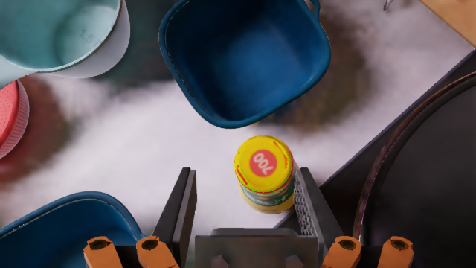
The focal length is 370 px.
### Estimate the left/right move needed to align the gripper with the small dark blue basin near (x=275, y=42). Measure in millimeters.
Around 47mm right.

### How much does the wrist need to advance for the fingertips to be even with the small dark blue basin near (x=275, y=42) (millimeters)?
Roughly 329mm ahead of the tips.

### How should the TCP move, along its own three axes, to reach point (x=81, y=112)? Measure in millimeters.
Move the gripper 223mm left, 61mm down and 307mm forward.

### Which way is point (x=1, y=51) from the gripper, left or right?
Looks like left.

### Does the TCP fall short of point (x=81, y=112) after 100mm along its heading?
Yes

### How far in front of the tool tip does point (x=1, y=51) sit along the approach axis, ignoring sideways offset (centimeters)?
Around 26.3cm forward.

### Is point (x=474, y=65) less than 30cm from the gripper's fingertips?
No

